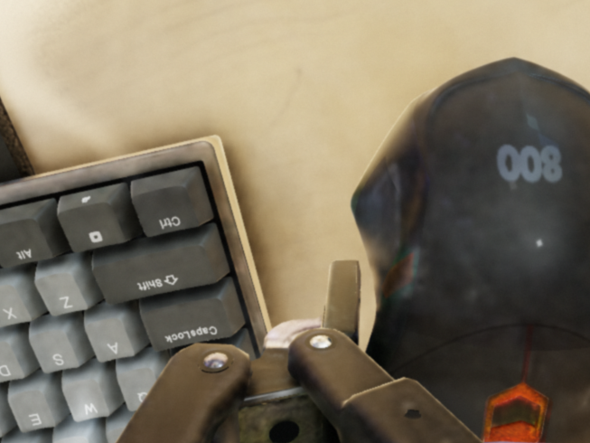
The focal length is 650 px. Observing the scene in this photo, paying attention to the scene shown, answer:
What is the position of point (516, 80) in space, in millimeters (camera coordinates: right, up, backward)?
(47, 30, -133)

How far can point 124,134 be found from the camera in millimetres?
226

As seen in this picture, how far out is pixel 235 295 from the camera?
217 millimetres

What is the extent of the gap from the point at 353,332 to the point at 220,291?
3.57 inches

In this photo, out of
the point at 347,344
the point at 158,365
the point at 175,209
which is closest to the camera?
the point at 347,344

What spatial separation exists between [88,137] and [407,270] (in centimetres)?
14.0

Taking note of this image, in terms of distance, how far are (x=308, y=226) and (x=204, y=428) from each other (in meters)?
0.137

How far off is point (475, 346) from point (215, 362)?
5.1cm

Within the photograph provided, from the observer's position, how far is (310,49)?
0.687 ft

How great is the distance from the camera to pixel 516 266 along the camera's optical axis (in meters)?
0.121

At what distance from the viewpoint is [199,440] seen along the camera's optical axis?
99mm

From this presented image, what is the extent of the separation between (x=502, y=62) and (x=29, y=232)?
0.151 meters

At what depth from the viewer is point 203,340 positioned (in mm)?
217

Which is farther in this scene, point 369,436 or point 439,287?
point 439,287

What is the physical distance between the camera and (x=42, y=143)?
23.0cm

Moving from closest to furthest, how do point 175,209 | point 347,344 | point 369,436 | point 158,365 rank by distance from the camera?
point 369,436, point 347,344, point 175,209, point 158,365

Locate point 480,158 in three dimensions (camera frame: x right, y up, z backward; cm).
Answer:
(3.7, 1.2, -12.6)

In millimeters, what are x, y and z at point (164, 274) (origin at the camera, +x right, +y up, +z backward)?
(-41, -16, -210)

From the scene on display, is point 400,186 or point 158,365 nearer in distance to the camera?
point 400,186

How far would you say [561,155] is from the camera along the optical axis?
0.405ft

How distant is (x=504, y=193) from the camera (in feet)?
0.402
